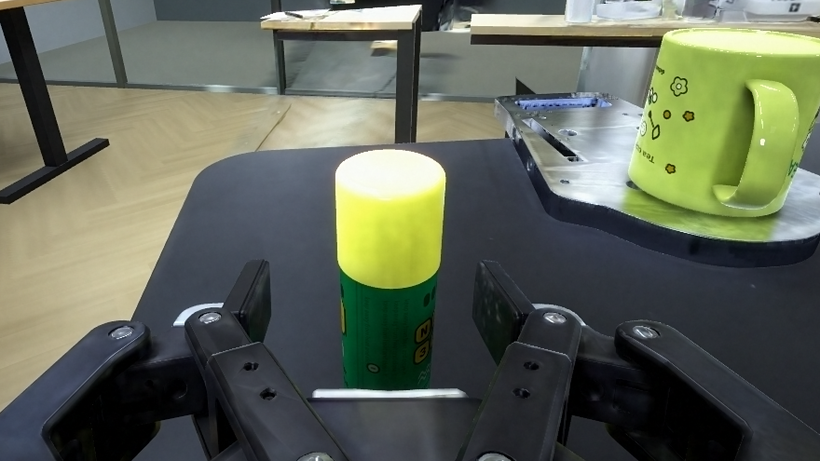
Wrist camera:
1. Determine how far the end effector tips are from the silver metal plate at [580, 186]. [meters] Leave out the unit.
0.220
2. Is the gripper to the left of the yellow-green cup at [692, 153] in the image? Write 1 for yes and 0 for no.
1
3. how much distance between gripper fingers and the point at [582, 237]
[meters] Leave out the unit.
0.196
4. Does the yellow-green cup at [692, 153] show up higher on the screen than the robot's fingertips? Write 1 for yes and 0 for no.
1
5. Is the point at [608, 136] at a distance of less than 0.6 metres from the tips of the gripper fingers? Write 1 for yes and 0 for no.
1
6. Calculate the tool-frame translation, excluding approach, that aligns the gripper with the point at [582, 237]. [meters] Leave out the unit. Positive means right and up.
0.139, -0.033
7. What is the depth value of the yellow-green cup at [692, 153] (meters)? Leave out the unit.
0.287
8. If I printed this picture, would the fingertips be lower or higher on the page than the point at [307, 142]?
lower
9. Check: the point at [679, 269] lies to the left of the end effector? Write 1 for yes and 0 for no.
0
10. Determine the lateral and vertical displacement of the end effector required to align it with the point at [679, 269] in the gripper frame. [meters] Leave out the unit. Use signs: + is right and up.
0.178, -0.040
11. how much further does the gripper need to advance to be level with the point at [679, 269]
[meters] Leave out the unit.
0.100
